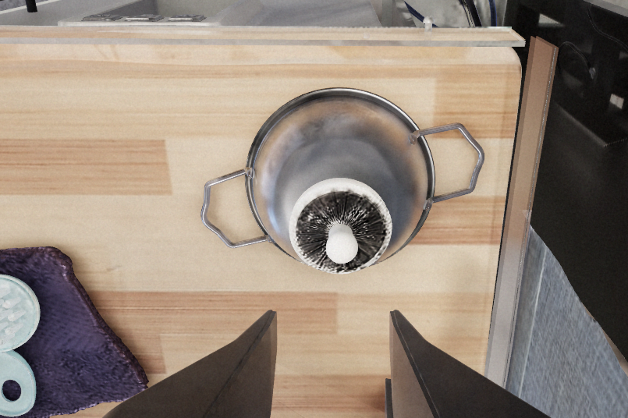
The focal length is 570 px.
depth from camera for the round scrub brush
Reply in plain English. The camera is separated from the round scrub brush by 11.4 in.
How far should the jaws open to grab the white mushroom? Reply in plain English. The white mushroom has a width of 1.8 in.
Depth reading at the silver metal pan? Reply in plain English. The camera sees the silver metal pan at a depth of 10.2 in.
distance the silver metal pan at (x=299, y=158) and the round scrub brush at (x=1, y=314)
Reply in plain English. The silver metal pan at (x=299, y=158) and the round scrub brush at (x=1, y=314) are 6.9 in apart.
